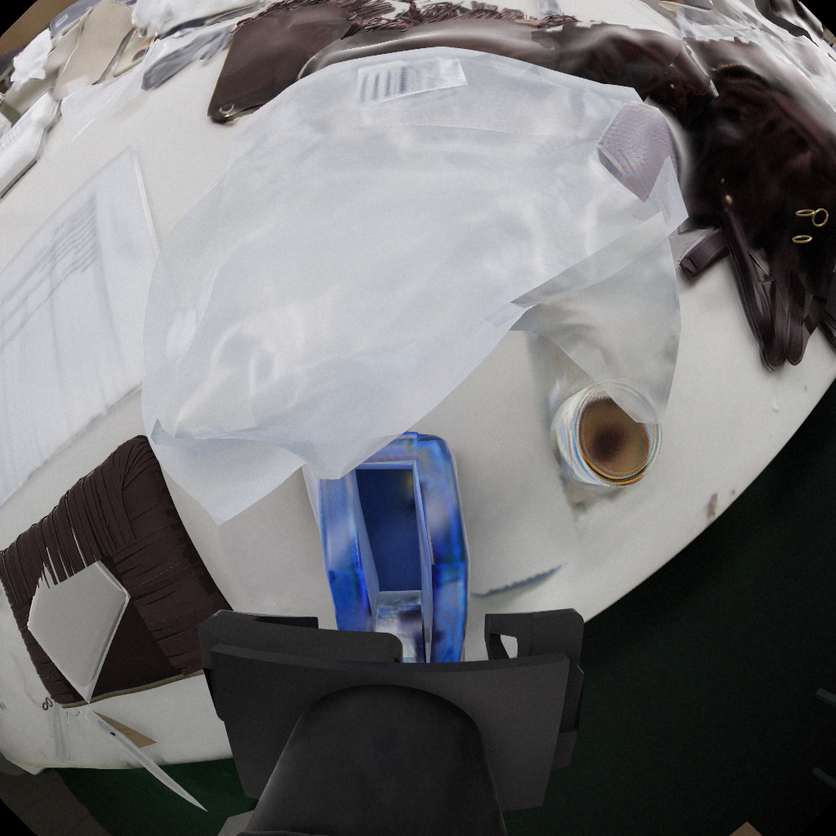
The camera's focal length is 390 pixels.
**How far is the brown pleated bag seen at <119, 504> from the tool's pointing line, up or down, in the wrist camera image (millimeters)? Use signs: + is down.**
-54

**How far do I shift left or right to line up with the small white pouch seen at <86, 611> (millimeters)? Positive means left.**
+253

**Give the two-axis move, ignoring depth, that centers the gripper on point <802, 340>. Measure in millimeters. Count left and down as positive.**
(-391, -195)

**Align with the brown pleated bag seen at <119, 504>: left or right?**
left

**Which direction, up or down in its own view, must the hand go to point right at the small white pouch?**
down

**how far left or right do the fingers have to go to be in line with point <384, 539>
Measure in millimeters. Count left as positive.**
+11

